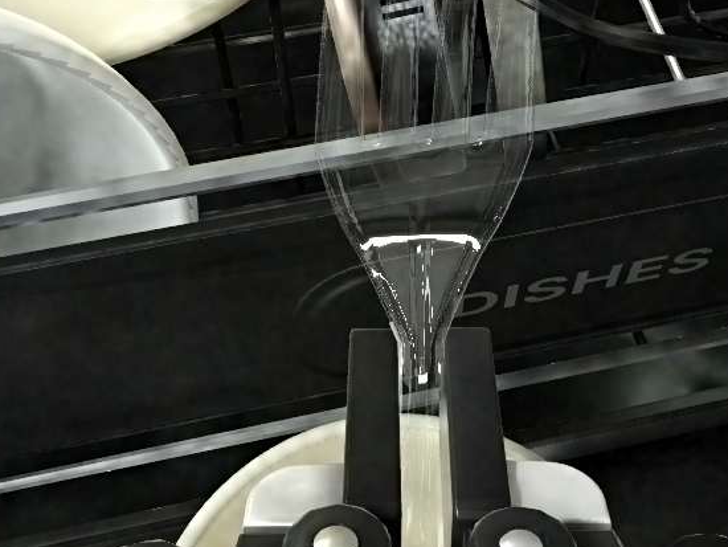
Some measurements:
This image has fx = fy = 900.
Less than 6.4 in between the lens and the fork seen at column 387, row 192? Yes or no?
Yes.
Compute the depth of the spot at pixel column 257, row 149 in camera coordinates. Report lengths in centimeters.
Somewhere near 27.7 cm.
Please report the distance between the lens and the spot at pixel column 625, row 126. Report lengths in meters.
Somewhere near 0.352 m.
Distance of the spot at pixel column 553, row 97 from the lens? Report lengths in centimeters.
Somewhere near 28.6 cm.
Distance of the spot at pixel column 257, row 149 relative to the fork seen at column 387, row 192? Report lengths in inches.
About 6.4 in.
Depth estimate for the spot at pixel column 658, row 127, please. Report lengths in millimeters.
Close to 351 mm.
